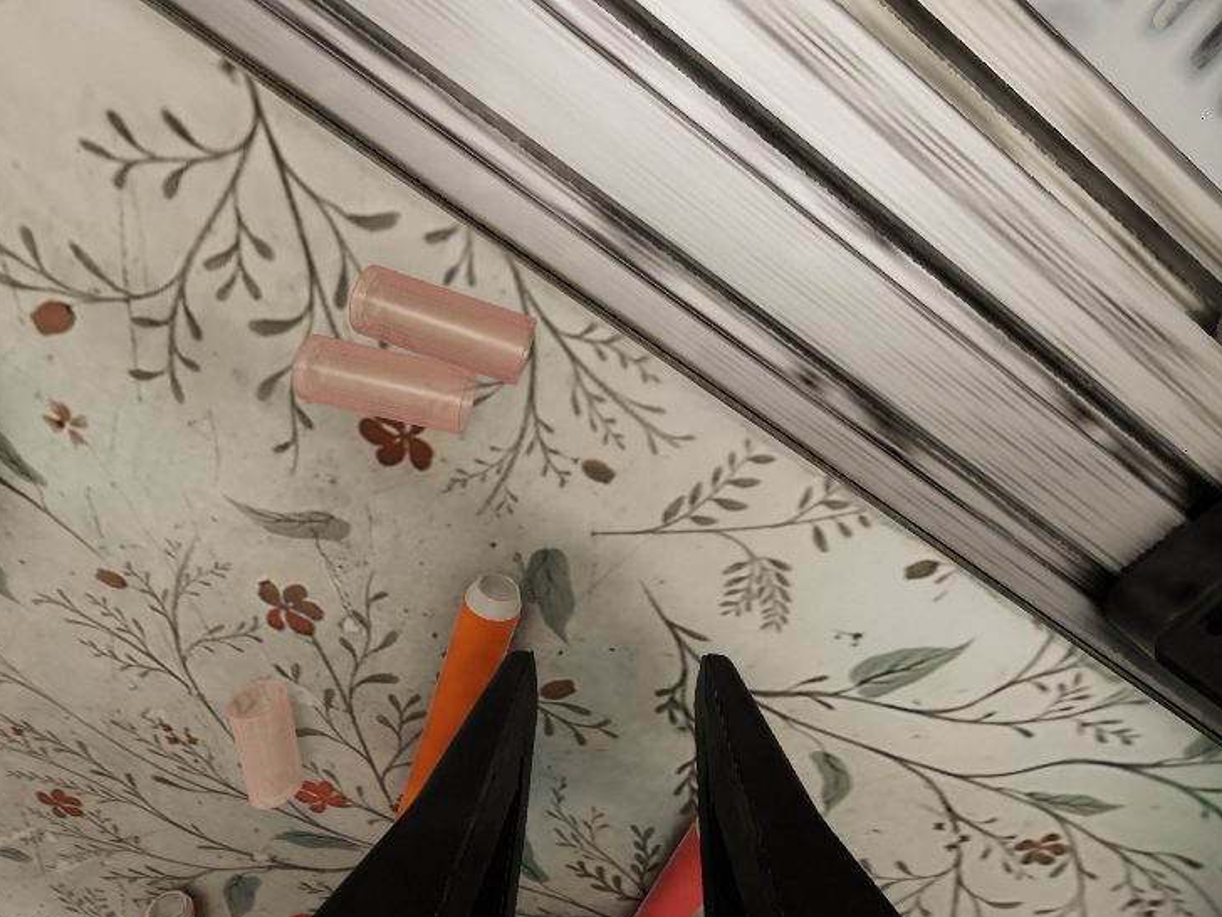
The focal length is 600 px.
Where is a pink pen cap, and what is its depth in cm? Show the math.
Location: (279, 766)
Opposite edges: (253, 682), (283, 804)
Span in the image = √((283 - 253)² + (804 - 682)²) = 126 px
Real span ≈ 3.8 cm
Distance = focal length × real span / span in the image = 600 × 3.8 / 126 = 18.1 cm
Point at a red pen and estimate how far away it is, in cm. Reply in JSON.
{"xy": [682, 896], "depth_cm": 18.5}
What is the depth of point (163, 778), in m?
0.193
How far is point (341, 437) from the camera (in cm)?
14.6
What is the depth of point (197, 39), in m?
0.115
